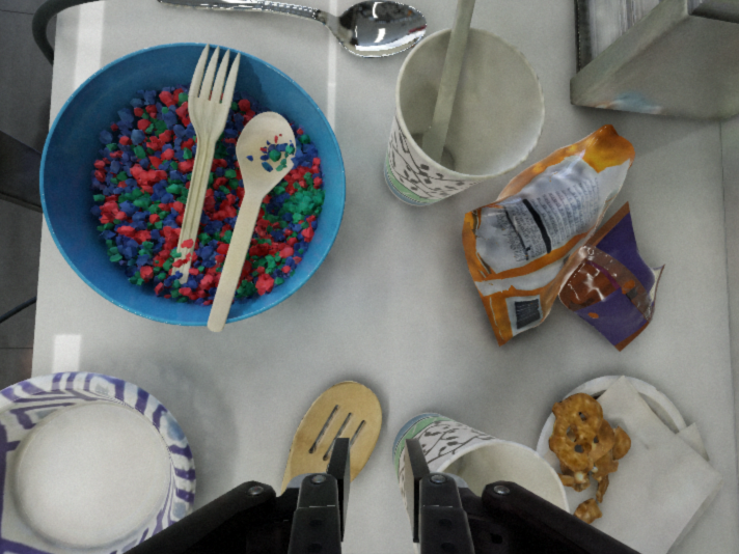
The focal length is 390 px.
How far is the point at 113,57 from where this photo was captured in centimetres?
29.9

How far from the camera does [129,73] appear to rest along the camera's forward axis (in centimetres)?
24.4

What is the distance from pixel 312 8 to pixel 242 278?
22.4 cm

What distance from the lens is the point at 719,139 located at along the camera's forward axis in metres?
0.381

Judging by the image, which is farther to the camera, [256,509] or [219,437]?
[219,437]

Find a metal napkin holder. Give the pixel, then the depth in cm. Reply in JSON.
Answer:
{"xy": [726, 81], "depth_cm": 31.5}

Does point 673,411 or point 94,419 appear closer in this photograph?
point 94,419

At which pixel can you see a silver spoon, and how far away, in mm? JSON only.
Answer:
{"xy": [403, 27], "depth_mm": 320}

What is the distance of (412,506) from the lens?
0.133m

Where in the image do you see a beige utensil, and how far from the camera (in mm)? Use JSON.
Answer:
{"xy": [270, 128], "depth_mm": 269}

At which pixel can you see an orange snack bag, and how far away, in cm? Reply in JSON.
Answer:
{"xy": [552, 229], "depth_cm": 27.3}

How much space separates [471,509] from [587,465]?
25.8cm

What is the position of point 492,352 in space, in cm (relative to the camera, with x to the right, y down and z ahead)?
(10.5, 6.4, 33.0)

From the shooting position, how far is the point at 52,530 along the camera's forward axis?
0.270 metres

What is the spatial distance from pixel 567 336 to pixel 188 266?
1.017 feet

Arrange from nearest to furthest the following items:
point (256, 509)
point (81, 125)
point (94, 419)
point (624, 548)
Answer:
point (624, 548) → point (256, 509) → point (81, 125) → point (94, 419)

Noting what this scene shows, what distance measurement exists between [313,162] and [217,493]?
252 mm

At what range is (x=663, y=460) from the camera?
1.062 ft

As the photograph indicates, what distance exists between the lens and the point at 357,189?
1.054 ft

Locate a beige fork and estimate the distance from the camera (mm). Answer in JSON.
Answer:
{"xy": [214, 119], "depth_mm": 241}

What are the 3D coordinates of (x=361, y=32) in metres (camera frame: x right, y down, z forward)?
(-0.006, -0.206, 0.329)

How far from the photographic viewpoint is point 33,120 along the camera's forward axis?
42.55 inches
